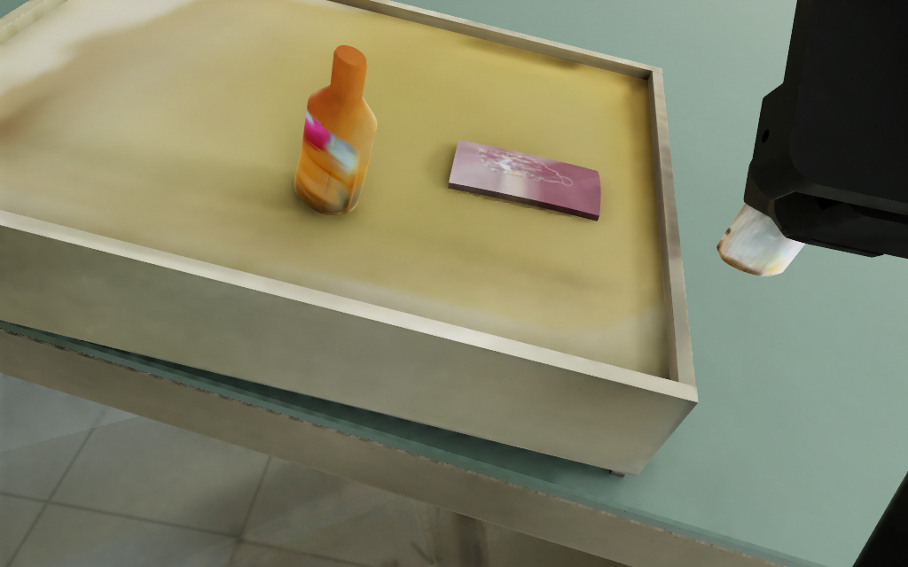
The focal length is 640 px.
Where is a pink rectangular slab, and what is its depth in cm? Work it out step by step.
Location: (511, 172)
Edge pixels: (453, 163), (600, 196)
Size in pixels = √((600 - 453)² + (196 - 163)²) = 151 px
Physical size ≈ 6.4 cm
Distance = focal length × physical size / size in pixels = 640 × 6.4 / 151 = 27.1 cm
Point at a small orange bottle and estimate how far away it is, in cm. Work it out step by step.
Location: (326, 161)
Edge pixels: (325, 214), (353, 47)
Size in pixels = √((353 - 325)² + (214 - 47)²) = 169 px
Physical size ≈ 6.2 cm
Distance = focal length × physical size / size in pixels = 640 × 6.2 / 169 = 23.5 cm
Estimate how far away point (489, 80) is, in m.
0.33
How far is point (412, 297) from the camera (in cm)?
22.0
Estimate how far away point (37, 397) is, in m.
1.10
